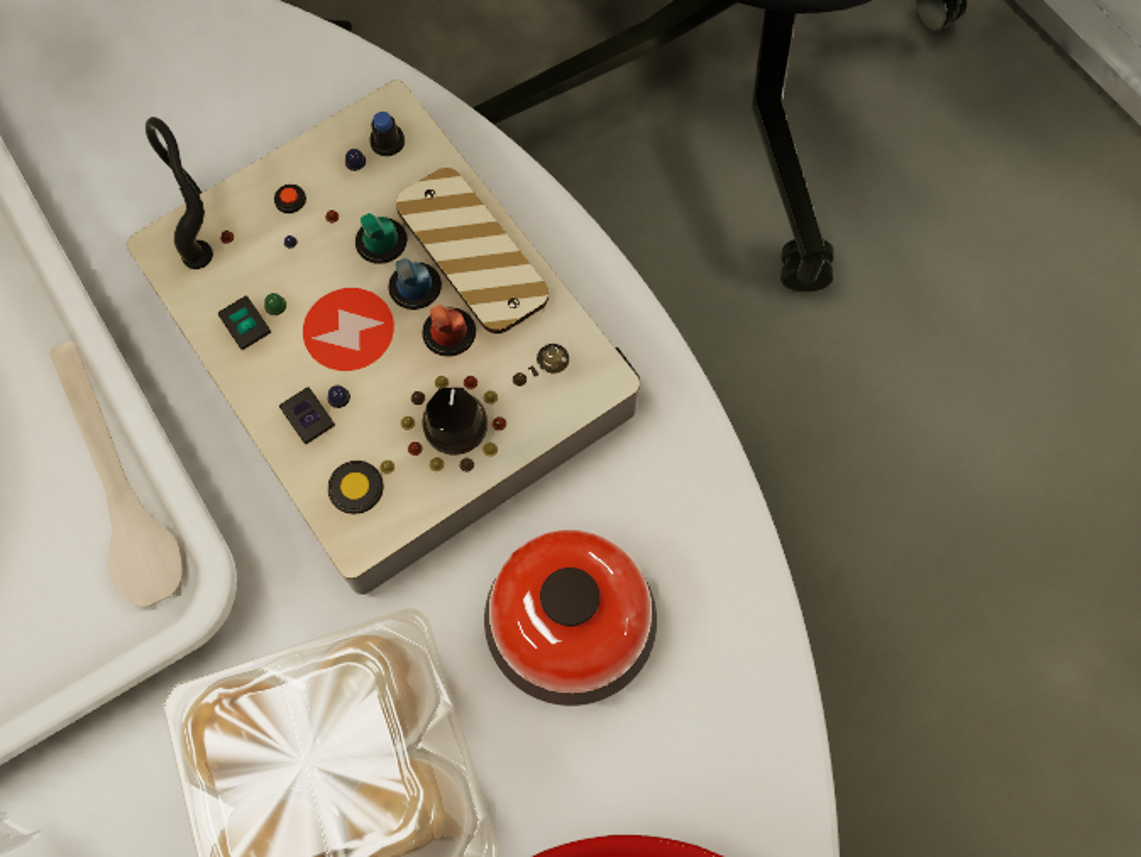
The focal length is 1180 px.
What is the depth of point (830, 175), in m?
1.39
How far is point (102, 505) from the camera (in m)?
0.52
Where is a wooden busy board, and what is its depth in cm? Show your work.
Position in the image: (344, 261)
Opposite edges: (240, 420), (522, 232)
Size in the image = sqrt((522 - 240)^2 + (420 - 232)^2) = 339 px
True size: about 14.8 cm
Distance from the camera = focal length * true size / size in the image = 1180 * 14.8 / 339 = 51.5 cm
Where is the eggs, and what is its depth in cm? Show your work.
Position in the image: (374, 790)
Opposite edges: (189, 829), (465, 738)
Size in the image = sqrt((465 - 189)^2 + (829 - 738)^2) = 291 px
True size: about 10.5 cm
Distance from the camera = focal length * true size / size in the image = 1180 * 10.5 / 291 = 42.6 cm
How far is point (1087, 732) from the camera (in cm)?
117.1
